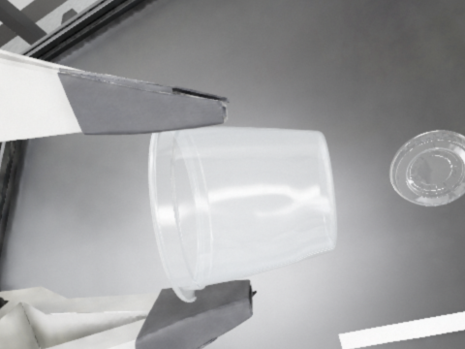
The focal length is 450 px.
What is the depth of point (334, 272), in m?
0.272
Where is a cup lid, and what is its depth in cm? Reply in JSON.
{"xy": [450, 162], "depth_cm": 25.5}
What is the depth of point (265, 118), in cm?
34.7
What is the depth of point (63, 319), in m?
0.120
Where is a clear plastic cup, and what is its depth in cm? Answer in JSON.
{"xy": [201, 186], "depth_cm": 8.8}
